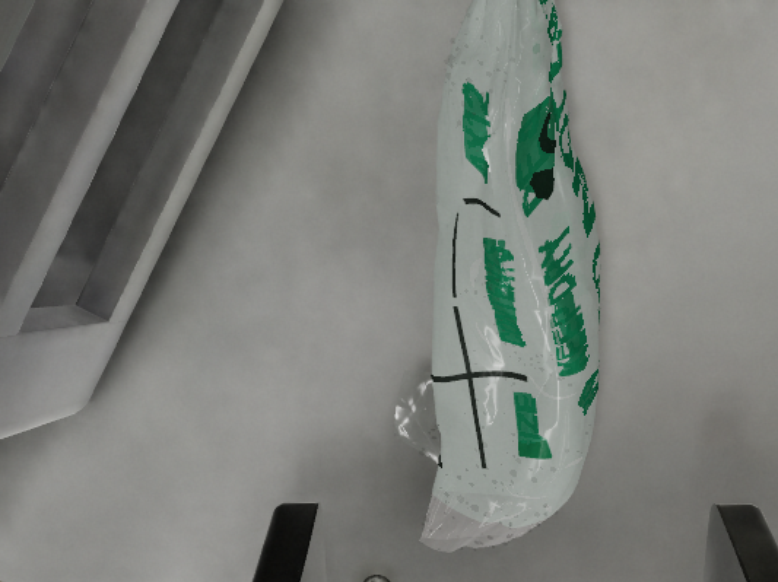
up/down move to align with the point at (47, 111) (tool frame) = 6.4 centimeters up
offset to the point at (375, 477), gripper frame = 2.7 centimeters to the left, 2.4 centimeters down, 5.5 centimeters forward
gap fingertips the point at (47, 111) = 9.8 centimeters
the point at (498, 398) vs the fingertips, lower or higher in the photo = higher
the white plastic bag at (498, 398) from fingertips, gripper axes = 0.1 centimeters to the left, 0.1 centimeters up, 4.4 centimeters forward
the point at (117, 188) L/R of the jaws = left
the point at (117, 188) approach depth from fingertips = 7.1 centimeters
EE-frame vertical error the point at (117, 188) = 3.6 centimeters up
